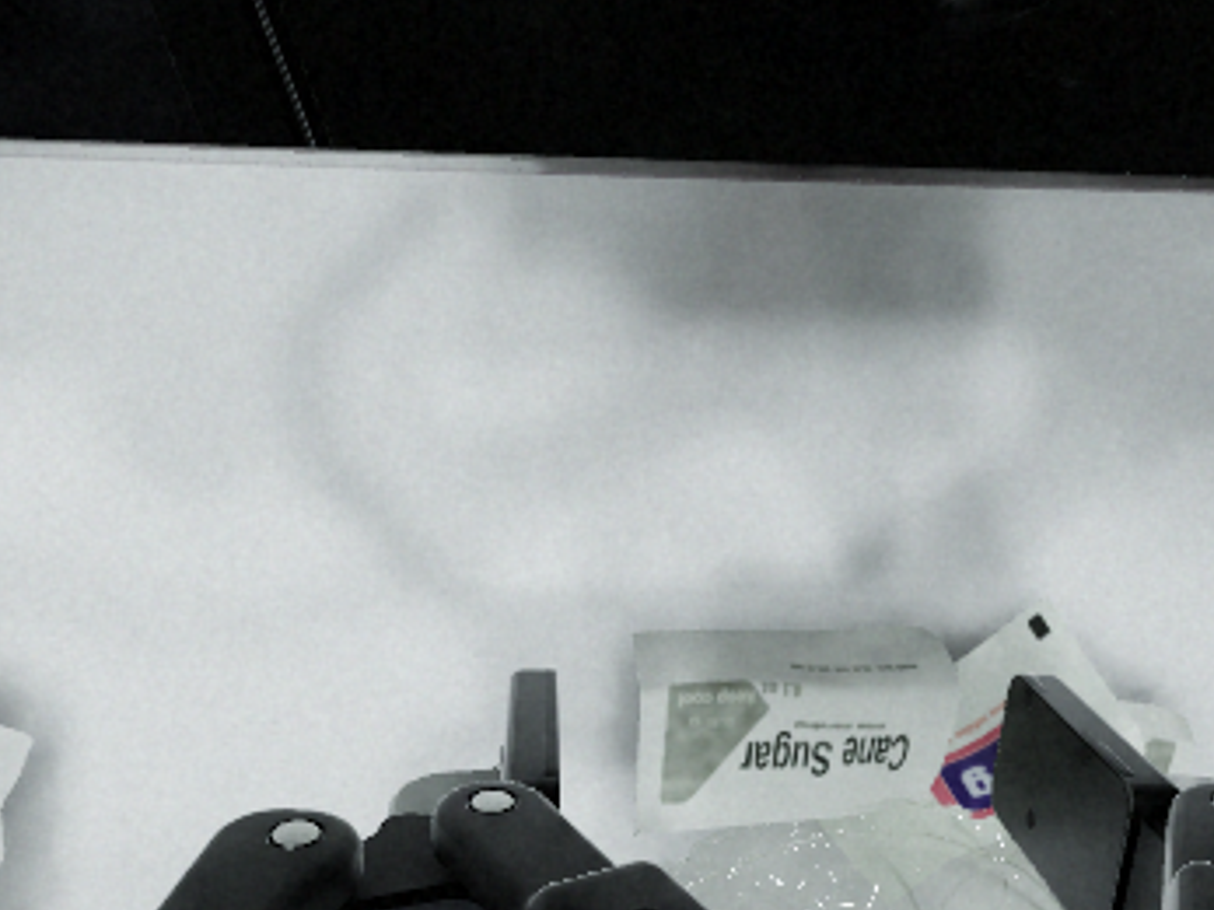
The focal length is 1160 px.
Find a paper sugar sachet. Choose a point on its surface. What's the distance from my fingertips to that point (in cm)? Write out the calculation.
Where the fingertips would meet: at (774, 715), depth ~ 17.0 cm
Paper sugar sachet: at (704, 712), depth ~ 19.0 cm
Ahead = object depth - fingertip depth = 19.0 - 17.0 = 2.0 cm
Right of the fingertips ~ -0.9 cm
Down from the fingertips ~ 0.1 cm
Straight-line distance = sqrt(ahead**2 + right**2 + down**2) = sqrt(2.0**2 + (-0.9)**2 + 0.1**2) = 2.2 cm
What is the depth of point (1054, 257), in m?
0.185
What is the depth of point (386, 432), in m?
0.179
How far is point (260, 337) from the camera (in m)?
0.171
